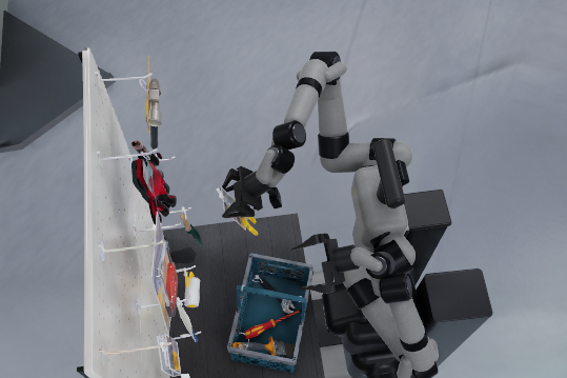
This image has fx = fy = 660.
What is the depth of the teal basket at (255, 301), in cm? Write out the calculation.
Real span ≈ 33.0 cm
Edge pixels: (259, 365), (279, 258)
Span in the image = √((279 - 259)² + (365 - 258)²) = 109 px
Depth = focal length × real span / span in the image = 660 × 33.0 / 109 = 199.8 cm
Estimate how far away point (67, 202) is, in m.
3.182
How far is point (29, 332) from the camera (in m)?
2.897
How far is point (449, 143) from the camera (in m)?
3.365
